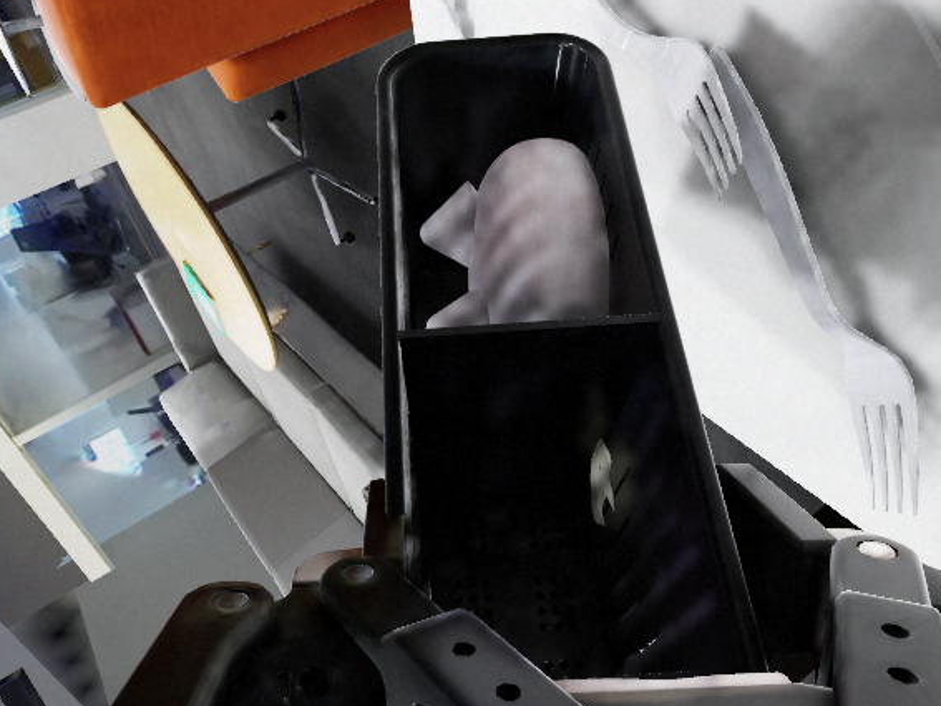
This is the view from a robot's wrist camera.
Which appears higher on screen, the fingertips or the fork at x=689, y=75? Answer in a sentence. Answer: In the 2D image, the fork at x=689, y=75 appears higher than the fingertips.
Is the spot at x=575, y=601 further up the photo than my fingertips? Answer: No.
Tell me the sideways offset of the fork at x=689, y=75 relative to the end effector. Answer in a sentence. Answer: The off-center distance of the fork at x=689, y=75 from the gripper centerline is 6.3 cm to the right.
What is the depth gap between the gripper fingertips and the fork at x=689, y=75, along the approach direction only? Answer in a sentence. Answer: In the pointing direction, the distance still to close between the jaws and the fork at x=689, y=75 is 11.2 cm.
